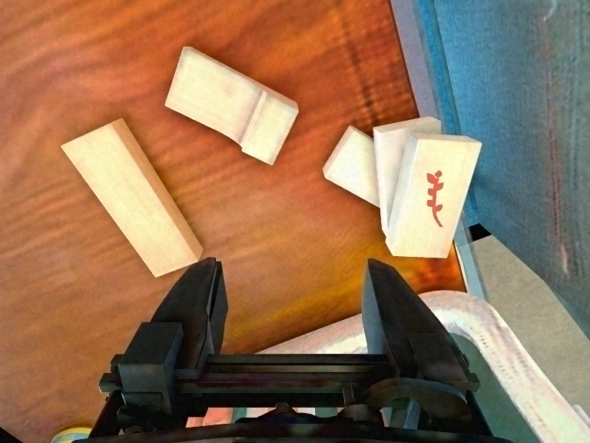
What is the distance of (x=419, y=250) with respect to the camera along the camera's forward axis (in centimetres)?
17.5

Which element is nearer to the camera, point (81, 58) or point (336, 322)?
point (81, 58)

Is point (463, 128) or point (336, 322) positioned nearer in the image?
point (336, 322)

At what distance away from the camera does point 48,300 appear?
0.237 metres

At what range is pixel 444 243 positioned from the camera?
173 mm

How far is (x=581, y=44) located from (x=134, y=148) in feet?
1.025

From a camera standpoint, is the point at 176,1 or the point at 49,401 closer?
the point at 176,1

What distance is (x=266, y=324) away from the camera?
25.2 cm

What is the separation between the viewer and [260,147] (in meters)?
0.165

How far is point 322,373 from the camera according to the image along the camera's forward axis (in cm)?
9.2

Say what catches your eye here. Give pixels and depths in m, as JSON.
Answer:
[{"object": "rectangular block", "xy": [416, 234], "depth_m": 0.171}]

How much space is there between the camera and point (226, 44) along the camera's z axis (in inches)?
6.71

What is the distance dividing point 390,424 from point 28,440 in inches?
14.33

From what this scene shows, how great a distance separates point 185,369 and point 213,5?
16.0 cm

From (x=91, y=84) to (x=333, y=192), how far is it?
5.61 inches

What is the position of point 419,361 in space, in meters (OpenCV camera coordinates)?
(0.032, 0.036, 0.087)

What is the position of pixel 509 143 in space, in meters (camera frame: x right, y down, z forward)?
(0.228, -0.083, 0.362)

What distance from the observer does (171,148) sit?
0.631ft
